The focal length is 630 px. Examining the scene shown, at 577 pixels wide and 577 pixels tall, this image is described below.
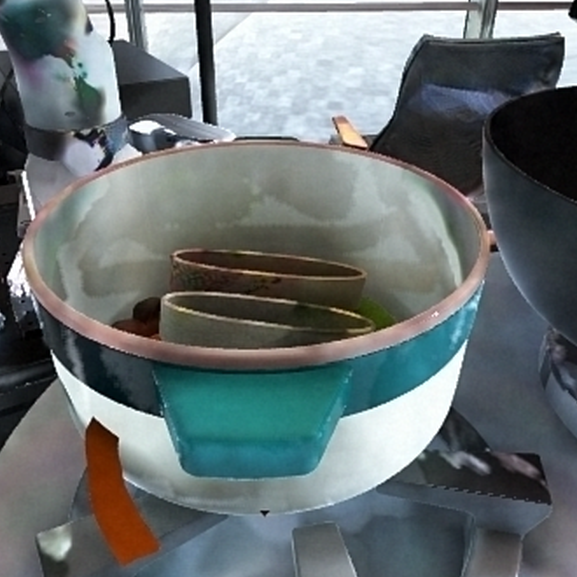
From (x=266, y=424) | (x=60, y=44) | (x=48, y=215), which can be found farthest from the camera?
(x=60, y=44)

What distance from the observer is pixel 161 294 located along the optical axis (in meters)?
0.236

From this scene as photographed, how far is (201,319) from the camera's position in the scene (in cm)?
16.0

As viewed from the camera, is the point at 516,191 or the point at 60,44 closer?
the point at 516,191

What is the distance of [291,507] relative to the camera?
150mm

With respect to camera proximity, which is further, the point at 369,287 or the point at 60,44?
the point at 60,44

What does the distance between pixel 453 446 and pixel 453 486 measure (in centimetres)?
3.2

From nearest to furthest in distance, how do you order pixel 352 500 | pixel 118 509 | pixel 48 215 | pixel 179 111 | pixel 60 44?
pixel 118 509 < pixel 48 215 < pixel 352 500 < pixel 60 44 < pixel 179 111

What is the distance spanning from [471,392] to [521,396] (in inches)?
0.75

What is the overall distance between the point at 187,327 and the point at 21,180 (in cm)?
70.7

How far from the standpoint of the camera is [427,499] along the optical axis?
173mm

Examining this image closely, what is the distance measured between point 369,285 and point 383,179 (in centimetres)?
4.3

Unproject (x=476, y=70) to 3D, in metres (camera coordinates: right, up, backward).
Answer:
(0.590, 0.682, -1.944)

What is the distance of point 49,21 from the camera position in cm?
63.4

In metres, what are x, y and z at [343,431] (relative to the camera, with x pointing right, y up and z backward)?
(0.012, -0.032, -0.139)

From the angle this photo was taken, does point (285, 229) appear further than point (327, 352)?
Yes

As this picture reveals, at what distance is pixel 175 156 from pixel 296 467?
13.6cm

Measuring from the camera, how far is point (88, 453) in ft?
0.473

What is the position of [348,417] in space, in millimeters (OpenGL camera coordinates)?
(13, -28, -137)

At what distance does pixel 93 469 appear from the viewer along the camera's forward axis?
142 millimetres

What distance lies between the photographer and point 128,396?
0.444 ft

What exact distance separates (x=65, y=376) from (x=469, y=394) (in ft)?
0.496

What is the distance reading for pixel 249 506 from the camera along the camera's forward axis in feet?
0.487
